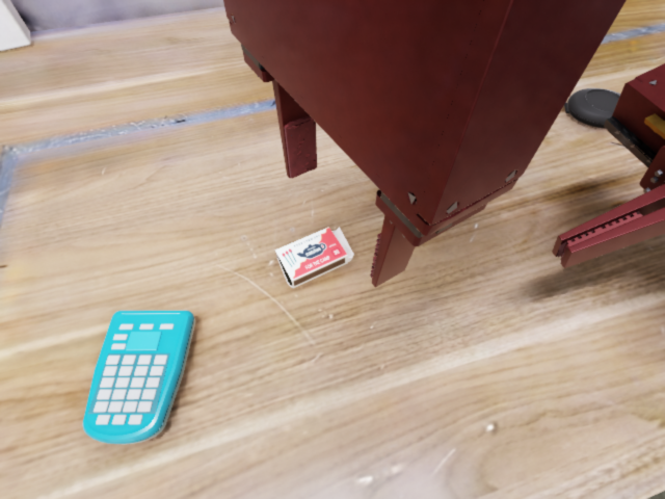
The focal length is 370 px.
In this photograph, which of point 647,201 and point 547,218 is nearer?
point 647,201

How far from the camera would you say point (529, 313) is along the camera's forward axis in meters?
0.306

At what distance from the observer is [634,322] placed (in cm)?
30.1

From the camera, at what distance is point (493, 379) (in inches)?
10.86

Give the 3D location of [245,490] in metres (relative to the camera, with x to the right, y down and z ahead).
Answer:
(-0.055, 0.153, 0.238)

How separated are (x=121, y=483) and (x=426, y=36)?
29.6cm

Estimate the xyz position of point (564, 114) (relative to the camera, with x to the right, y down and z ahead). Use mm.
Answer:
(281, -163, 451)

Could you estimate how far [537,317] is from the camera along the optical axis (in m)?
0.304

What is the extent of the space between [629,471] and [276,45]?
328 mm

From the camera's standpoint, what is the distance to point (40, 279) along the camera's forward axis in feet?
1.063

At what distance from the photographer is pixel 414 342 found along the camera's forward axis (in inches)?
11.49

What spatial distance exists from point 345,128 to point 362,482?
0.721ft

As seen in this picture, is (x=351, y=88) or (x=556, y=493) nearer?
(x=351, y=88)

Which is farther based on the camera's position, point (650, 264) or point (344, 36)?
point (650, 264)

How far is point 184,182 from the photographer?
38.8 centimetres

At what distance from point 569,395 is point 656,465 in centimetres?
6.0

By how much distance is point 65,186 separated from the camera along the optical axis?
38.5 cm
